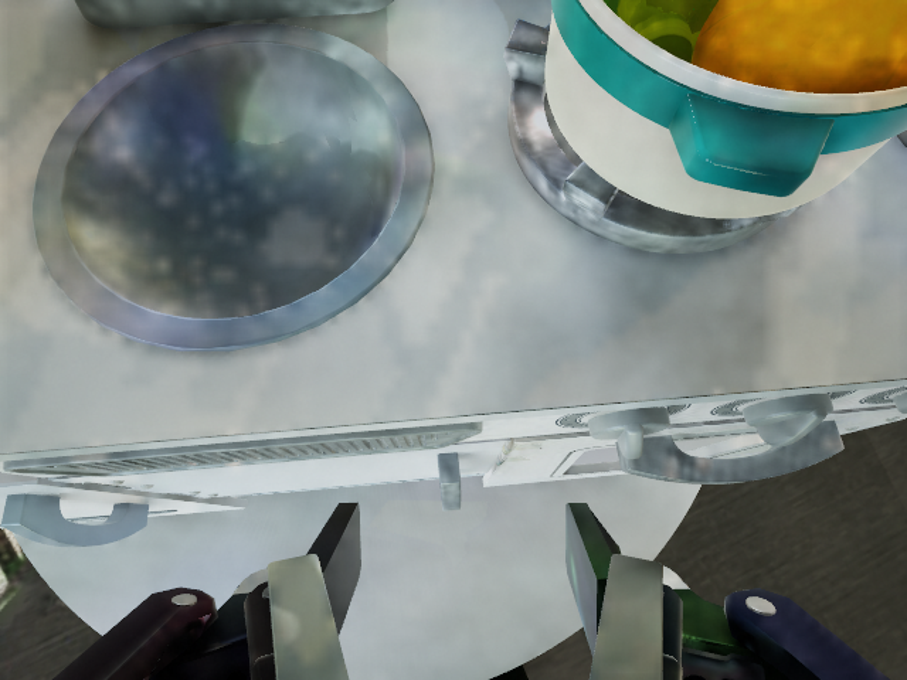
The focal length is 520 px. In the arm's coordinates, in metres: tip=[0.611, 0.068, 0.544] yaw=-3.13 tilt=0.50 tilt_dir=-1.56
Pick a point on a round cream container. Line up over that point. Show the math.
Round cream container: at (654, 104)
Spot straight below the gripper: (453, 529)
Error right in the picture ≈ 0.052 m
Error up in the picture ≈ 0.108 m
Picture right, in the arm's axes = (cos(yaw), sin(yaw)) = (cos(-3.13), sin(-3.13)) = (-1.000, -0.012)
Picture up, in the arm's axes = (-sin(yaw), cos(yaw)) = (0.012, -1.000)
Move = error right · picture right + error up · picture up = 0.052 · (-1.000, -0.012) + 0.108 · (0.012, -1.000) = (-0.051, -0.109) m
New position = tip + move = (0.611, 0.068) + (-0.051, -0.109) = (0.560, -0.041) m
Distance to move = √((-0.051)² + (-0.109)²) = 0.120 m
Lined up to begin with (within 0.02 m)? 0.120 ≥ 0.02, so no
